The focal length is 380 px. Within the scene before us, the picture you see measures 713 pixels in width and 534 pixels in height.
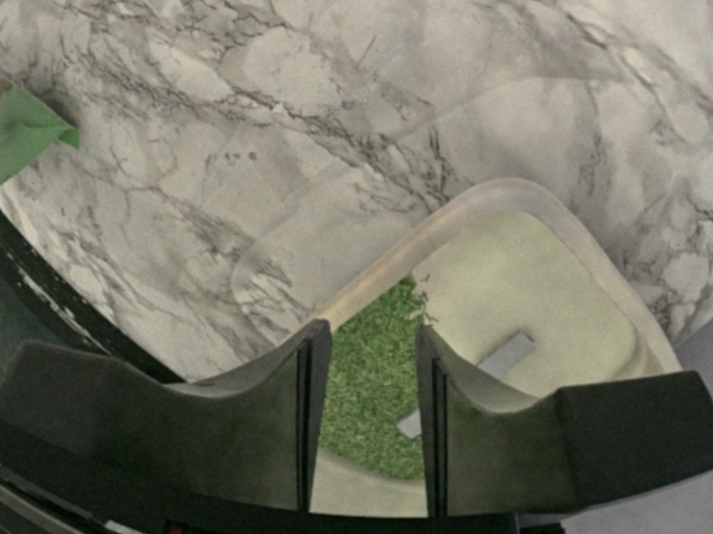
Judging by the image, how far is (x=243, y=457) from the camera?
6.7 centimetres

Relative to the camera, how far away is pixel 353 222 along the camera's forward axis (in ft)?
0.833

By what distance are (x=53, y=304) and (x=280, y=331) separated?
335mm

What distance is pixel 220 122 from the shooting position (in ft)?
0.762

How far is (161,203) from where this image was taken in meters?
0.274

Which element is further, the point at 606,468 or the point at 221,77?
the point at 221,77

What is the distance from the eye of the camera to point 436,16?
0.579 feet

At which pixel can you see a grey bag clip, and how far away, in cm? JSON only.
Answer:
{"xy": [508, 348], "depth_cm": 27.3}

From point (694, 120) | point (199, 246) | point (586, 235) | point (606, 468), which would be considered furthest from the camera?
point (199, 246)

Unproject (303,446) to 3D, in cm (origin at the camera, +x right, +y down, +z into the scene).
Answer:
(-1.7, 5.6, 11.0)

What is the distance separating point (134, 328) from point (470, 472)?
1.308ft

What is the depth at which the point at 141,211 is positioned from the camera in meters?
0.282

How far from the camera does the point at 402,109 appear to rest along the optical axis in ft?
0.686

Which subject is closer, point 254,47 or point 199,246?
point 254,47

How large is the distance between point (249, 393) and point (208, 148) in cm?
21.7

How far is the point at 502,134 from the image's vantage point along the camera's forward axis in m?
0.205

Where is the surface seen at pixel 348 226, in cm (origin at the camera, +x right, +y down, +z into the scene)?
(-0.6, -2.7, 25.6)

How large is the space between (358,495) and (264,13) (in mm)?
446
